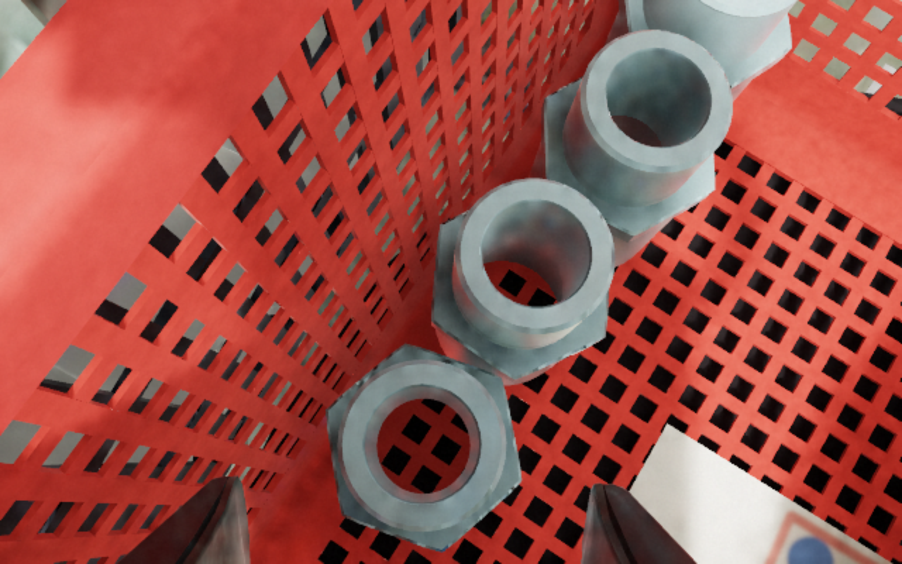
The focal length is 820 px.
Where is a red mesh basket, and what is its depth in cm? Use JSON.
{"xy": [106, 113], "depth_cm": 6.7}
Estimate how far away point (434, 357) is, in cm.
14.4
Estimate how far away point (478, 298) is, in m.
0.126
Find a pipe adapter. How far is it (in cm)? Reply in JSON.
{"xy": [489, 446], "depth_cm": 12.2}
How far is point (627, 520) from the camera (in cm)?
8.8
